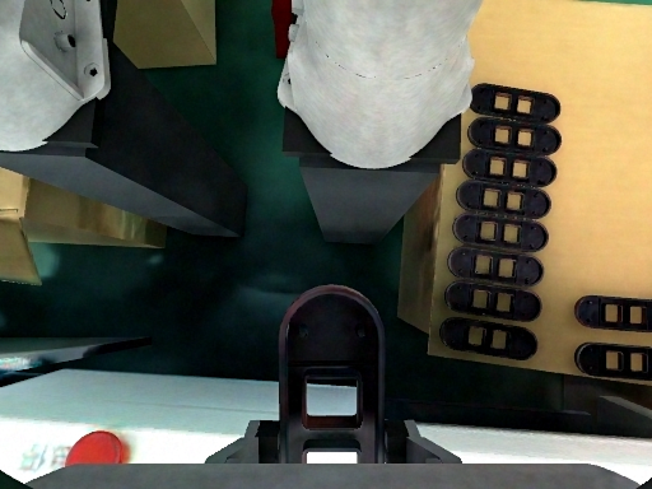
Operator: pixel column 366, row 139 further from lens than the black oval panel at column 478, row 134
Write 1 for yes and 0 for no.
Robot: 0
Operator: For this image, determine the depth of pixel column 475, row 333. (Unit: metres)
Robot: roughly 0.610 m
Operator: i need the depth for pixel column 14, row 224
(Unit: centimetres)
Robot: roughly 60.6 cm
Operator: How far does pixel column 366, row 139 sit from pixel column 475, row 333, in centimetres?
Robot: roughly 38.8 cm
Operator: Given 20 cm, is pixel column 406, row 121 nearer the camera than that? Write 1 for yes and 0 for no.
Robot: 0
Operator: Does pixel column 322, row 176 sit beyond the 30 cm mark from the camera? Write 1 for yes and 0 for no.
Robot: 1
